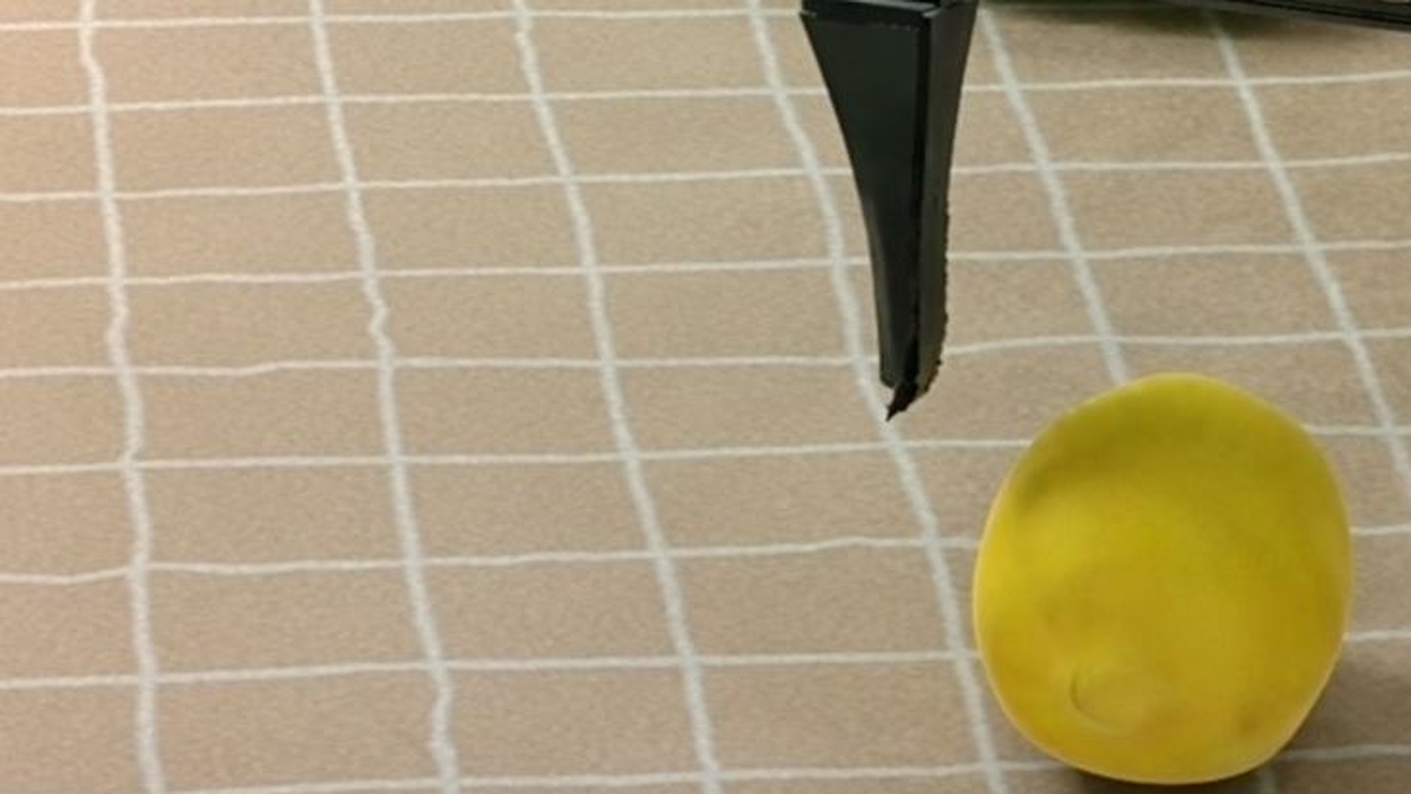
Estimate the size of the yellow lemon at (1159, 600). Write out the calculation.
Physical size ≈ 7.2 cm
Opposite edges: (1115, 778), (1215, 380)
Size in the image = √((1215 - 1115)² + (778 - 380)²) = 410 px
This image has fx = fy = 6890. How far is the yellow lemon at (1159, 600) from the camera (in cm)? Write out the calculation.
Depth = focal length · physical size / size in the image = 6890 · 7.2 / 410 = 121.0 cm
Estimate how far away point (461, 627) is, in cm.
122.2
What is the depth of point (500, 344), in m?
1.321
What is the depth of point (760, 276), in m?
1.352
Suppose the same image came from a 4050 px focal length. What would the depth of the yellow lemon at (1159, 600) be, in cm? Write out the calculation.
Depth = focal length · physical size / size in the image = 4050 · 7.2 / 410 = 71.1 cm
